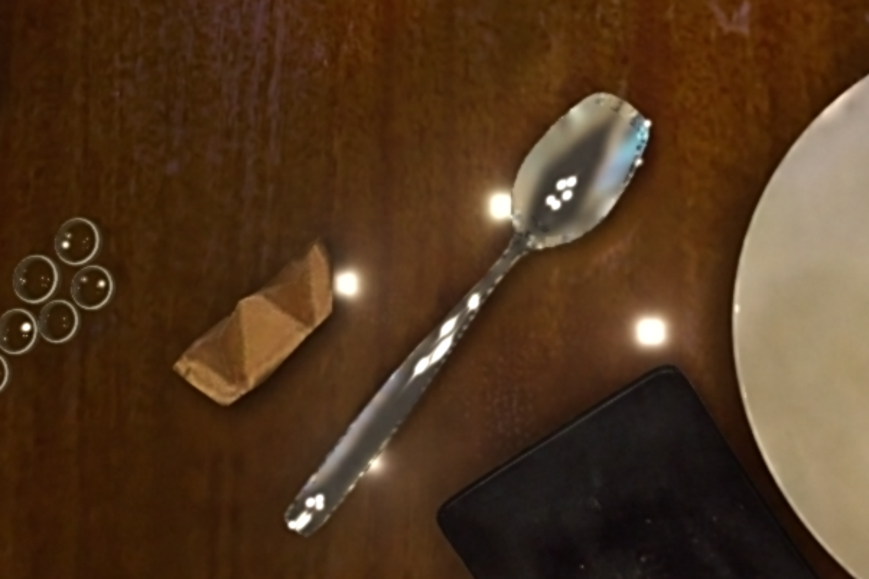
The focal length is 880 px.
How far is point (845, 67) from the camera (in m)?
0.340
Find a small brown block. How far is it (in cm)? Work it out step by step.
Location: (244, 342)
Edges: (199, 388), (333, 268)
Size in pixels = sqrt((333 - 199)**2 + (388 - 268)**2) = 180 px
Real size ~ 7.2 cm
Distance = focal length * real size / size in pixels = 880 * 7.2 / 180 = 35.2 cm
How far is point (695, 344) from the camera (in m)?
0.337
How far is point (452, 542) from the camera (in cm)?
31.1
